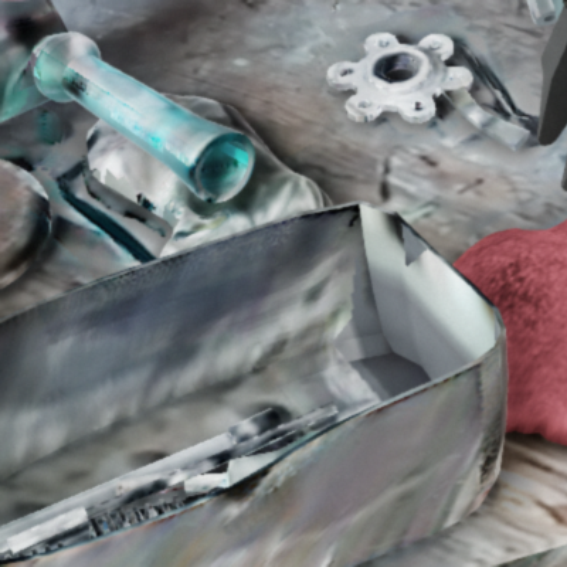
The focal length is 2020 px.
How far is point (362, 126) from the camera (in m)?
1.007
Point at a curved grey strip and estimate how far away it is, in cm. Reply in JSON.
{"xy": [503, 128], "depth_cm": 99.1}
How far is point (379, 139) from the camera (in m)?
1.000
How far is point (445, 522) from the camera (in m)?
0.825
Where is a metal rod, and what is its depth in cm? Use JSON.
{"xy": [87, 515], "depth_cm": 81.2}
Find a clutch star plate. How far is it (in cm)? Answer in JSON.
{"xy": [420, 64], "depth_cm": 102.3}
